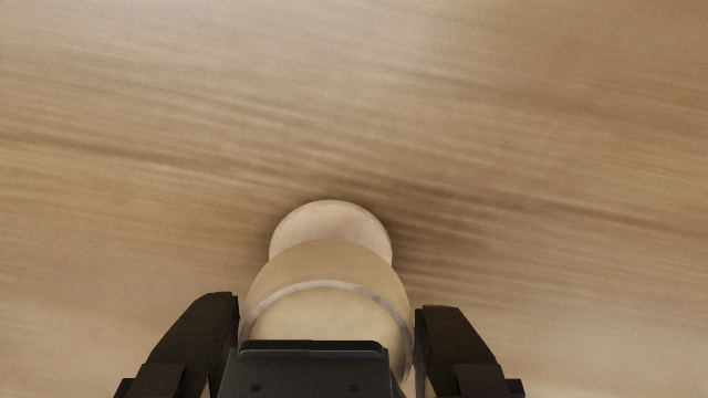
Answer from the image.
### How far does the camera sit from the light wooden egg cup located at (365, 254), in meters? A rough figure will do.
0.19 meters

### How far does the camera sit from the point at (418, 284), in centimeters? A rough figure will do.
24 centimeters

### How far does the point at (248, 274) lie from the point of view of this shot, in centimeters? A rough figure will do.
24 centimeters

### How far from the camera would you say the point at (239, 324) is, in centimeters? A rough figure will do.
18 centimeters

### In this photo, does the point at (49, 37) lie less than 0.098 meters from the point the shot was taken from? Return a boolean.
false

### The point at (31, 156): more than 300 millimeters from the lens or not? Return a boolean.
false

